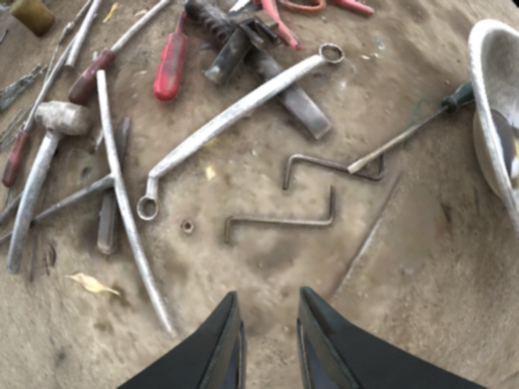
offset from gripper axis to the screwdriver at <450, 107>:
Right by 240 mm, up by 94 mm.
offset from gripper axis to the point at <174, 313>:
Left by 91 mm, down by 130 mm.
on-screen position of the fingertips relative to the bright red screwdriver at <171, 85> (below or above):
Below.
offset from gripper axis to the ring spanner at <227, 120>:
Left by 29 mm, up by 61 mm.
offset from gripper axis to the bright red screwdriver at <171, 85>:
Left by 91 mm, up by 101 mm.
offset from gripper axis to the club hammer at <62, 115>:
Left by 235 mm, up by 84 mm.
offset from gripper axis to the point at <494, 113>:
Right by 364 mm, up by 103 mm.
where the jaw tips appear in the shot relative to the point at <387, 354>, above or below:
Above.
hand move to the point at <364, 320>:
Right by 113 mm, down by 136 mm, forward by 101 mm.
